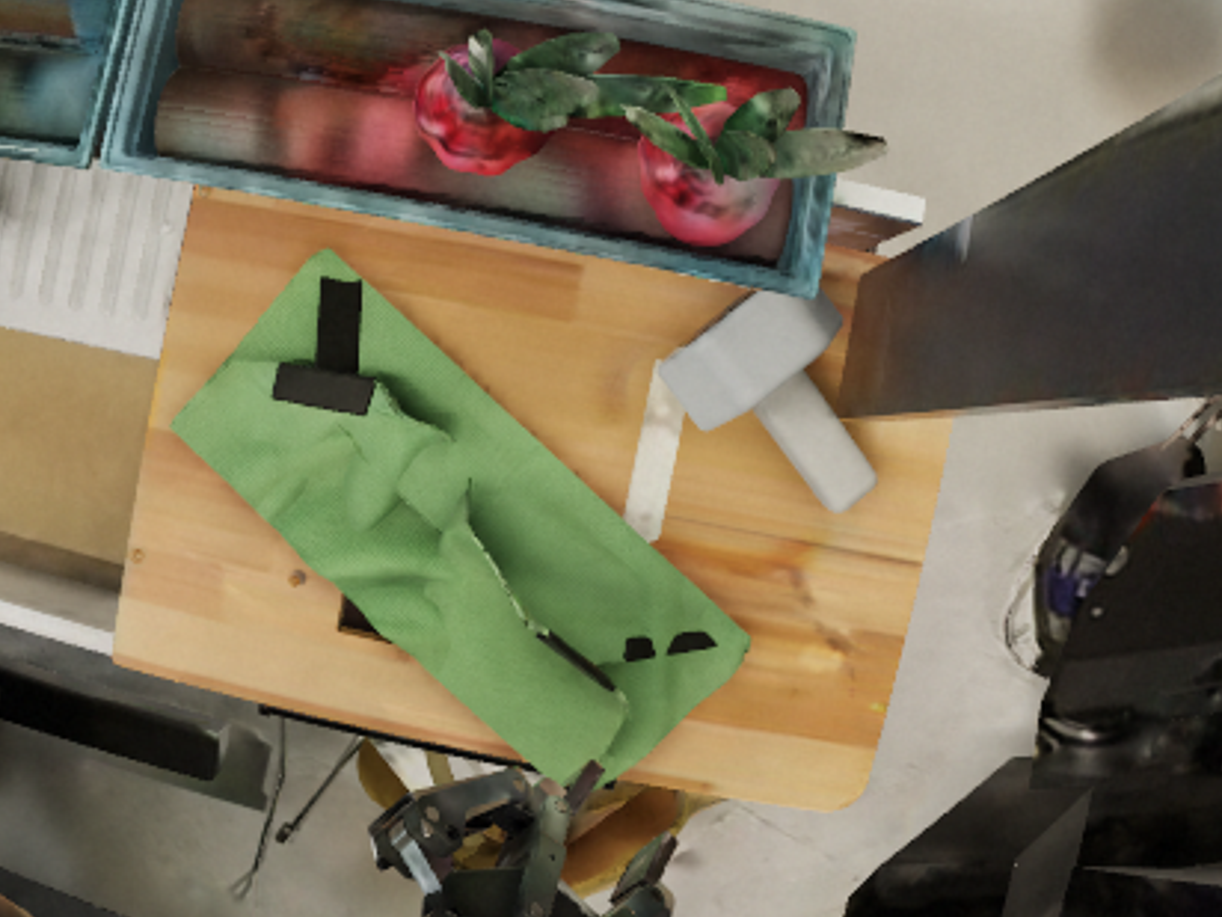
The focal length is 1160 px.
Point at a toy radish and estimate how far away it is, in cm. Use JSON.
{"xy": [754, 149], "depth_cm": 34.1}
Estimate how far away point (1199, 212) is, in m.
0.225
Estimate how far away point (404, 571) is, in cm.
55.1
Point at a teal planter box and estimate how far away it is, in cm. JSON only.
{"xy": [274, 37], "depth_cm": 41.5}
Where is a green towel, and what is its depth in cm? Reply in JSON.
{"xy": [606, 630], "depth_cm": 55.0}
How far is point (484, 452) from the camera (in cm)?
55.8
